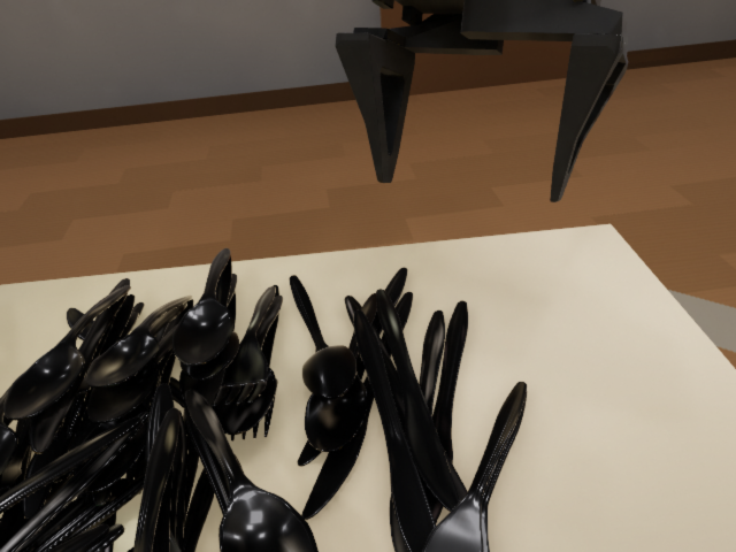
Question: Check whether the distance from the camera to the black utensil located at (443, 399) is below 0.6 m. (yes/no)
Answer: yes

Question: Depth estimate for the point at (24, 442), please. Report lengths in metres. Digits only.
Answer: 0.316

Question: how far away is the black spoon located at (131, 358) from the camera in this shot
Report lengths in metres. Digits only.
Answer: 0.327

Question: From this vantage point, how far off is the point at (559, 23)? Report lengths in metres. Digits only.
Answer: 0.284

